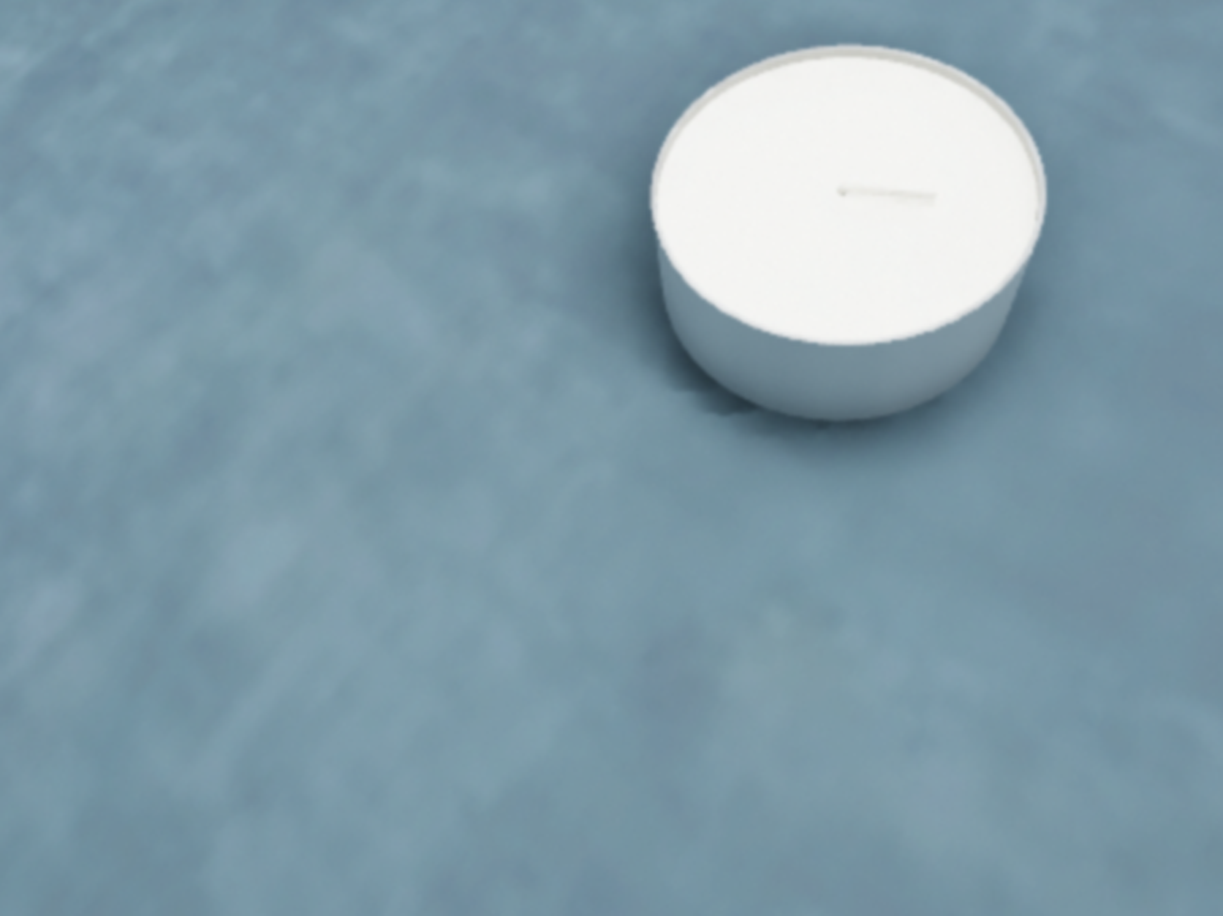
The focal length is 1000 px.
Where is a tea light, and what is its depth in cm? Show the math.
Position in the image: (846, 308)
Edge pixels: (654, 233), (1038, 233)
Apparent span = 1038 - 654 = 384 px
Real span: about 3.7 cm
Depth = focal length * real span / apparent span = 1000 * 3.7 / 384 = 9.6 cm
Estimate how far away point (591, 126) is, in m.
0.13
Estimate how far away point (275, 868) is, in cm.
9.1
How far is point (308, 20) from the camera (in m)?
0.15
